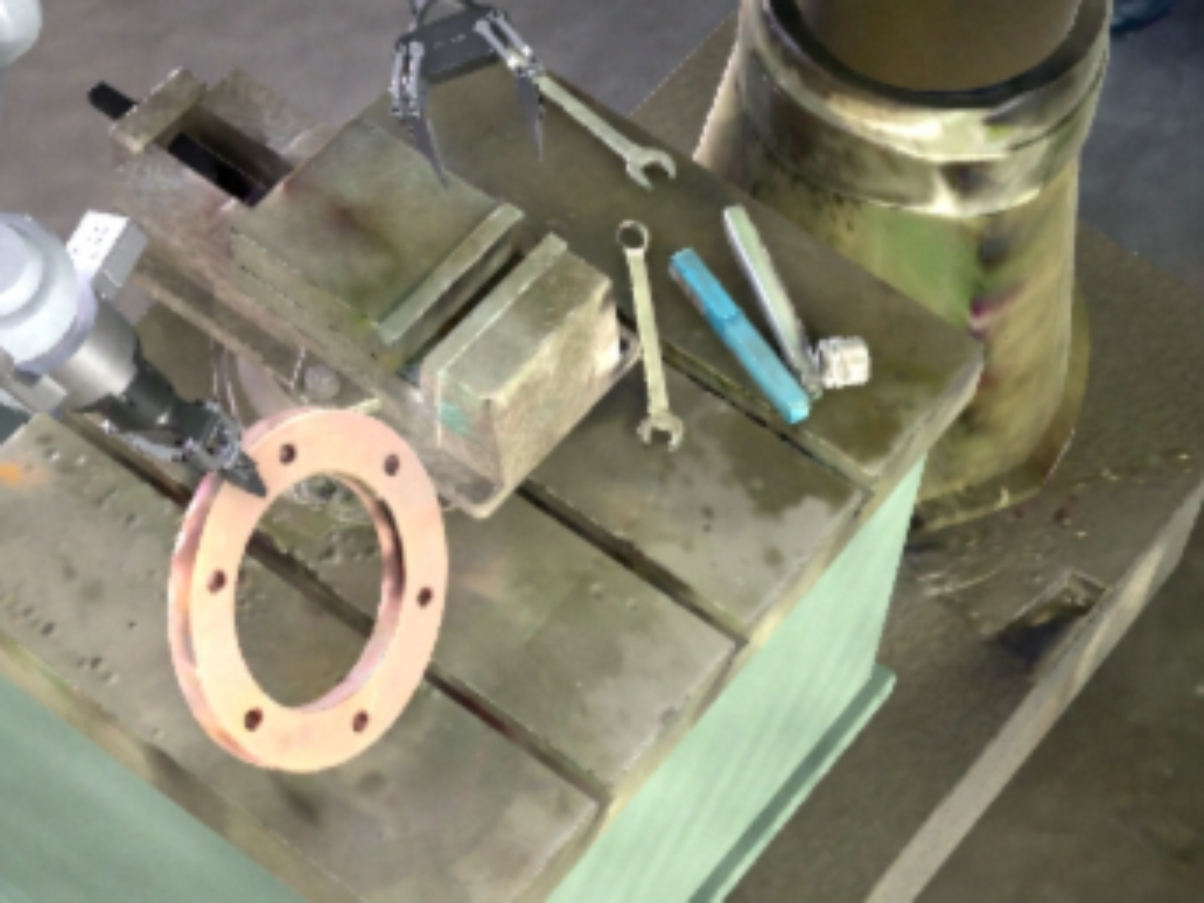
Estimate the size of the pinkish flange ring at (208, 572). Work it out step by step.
Real span ≈ 26.2 cm
Edges: (276, 769), (336, 410)
Span in the image = sqrt((336 - 276)^2 + (769 - 410)^2) = 364 px
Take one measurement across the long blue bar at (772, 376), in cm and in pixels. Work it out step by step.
Real span ≈ 10.6 cm
Edges: (727, 318), (804, 416)
Span in the image = sqrt((804 - 727)^2 + (416 - 318)^2) = 125 px
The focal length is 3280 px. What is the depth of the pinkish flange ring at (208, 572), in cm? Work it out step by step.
Distance = focal length * real span / span in the image = 3280 * 26.2 / 364 = 236.1 cm
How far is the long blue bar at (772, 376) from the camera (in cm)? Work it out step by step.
Distance = focal length * real span / span in the image = 3280 * 10.6 / 125 = 278.1 cm
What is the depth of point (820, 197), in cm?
299.0
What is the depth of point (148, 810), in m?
2.601
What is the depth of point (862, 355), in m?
2.671
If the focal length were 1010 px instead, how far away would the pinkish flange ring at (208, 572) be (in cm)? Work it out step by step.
Distance = focal length * real span / span in the image = 1010 * 26.2 / 364 = 72.7 cm
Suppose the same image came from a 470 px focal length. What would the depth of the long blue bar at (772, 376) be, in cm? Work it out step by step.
Distance = focal length * real span / span in the image = 470 * 10.6 / 125 = 39.9 cm
